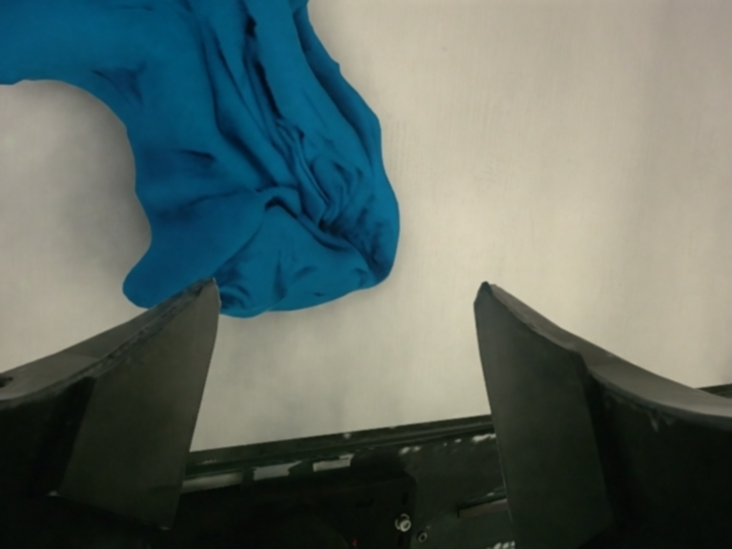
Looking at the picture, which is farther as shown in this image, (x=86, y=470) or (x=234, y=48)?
(x=234, y=48)

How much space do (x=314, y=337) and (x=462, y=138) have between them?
19.0cm

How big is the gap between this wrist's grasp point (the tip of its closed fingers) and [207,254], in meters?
0.105

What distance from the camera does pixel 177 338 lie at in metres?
0.113

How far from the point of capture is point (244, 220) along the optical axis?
0.231m

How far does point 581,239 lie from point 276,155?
0.317 metres

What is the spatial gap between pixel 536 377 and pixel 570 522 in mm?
27

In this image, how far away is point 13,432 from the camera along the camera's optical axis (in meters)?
0.062

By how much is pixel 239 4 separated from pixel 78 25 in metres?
0.073

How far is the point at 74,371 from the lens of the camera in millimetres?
78

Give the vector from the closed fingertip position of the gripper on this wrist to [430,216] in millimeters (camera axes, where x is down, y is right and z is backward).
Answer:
(-45, 55, -229)

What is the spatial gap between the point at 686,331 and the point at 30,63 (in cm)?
63.3

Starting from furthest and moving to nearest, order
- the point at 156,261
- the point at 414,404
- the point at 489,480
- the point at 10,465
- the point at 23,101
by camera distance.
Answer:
1. the point at 489,480
2. the point at 414,404
3. the point at 23,101
4. the point at 156,261
5. the point at 10,465

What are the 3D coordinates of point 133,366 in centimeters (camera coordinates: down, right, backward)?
(1.7, -4.4, -9.1)

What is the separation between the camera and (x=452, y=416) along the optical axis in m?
0.408

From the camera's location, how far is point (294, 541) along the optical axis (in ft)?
0.949

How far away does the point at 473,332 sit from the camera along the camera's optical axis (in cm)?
40.6

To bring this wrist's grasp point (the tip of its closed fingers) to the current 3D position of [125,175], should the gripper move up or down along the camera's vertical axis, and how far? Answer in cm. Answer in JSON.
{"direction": "up", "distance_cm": 5.7}

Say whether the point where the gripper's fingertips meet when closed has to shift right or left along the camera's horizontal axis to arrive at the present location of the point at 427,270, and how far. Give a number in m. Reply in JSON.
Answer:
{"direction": "right", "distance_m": 0.053}

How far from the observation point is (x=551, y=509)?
9.6 centimetres

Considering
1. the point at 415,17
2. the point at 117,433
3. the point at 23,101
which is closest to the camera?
the point at 117,433

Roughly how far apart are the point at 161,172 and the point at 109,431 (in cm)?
17.6

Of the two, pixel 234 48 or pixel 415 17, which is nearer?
pixel 234 48

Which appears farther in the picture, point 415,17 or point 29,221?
point 415,17

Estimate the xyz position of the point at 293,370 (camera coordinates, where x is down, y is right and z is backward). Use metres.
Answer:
(0.067, -0.051, -0.336)

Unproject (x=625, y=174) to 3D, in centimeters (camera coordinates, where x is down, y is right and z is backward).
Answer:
(-9.6, 25.1, -46.4)

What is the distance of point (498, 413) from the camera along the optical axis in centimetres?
12.9
